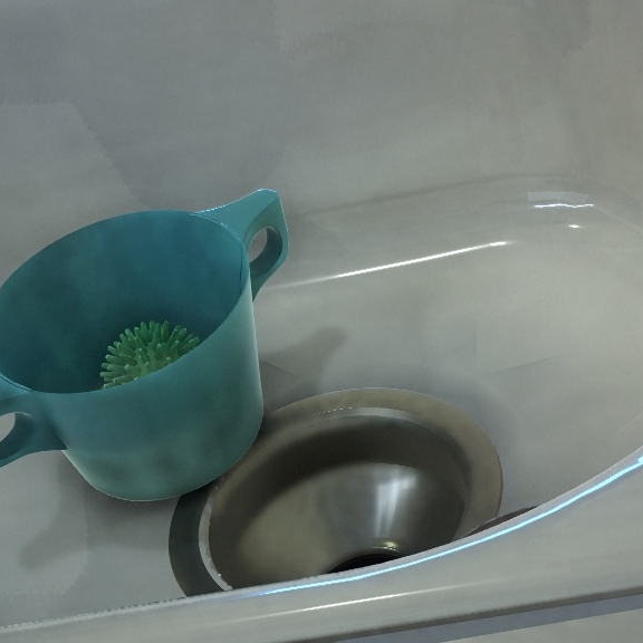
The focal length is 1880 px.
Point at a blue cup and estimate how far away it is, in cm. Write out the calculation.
Pixel: (209, 416)
Edge pixels: (91, 484), (132, 213)
Size in the image = sqrt((132 - 91)^2 + (484 - 213)^2) = 274 px
Actual size ≈ 9.9 cm
Depth = focal length * actual size / size in the image = 1880 * 9.9 / 274 = 67.9 cm
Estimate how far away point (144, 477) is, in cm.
64.2
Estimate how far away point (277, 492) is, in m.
0.68
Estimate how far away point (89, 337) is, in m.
0.69
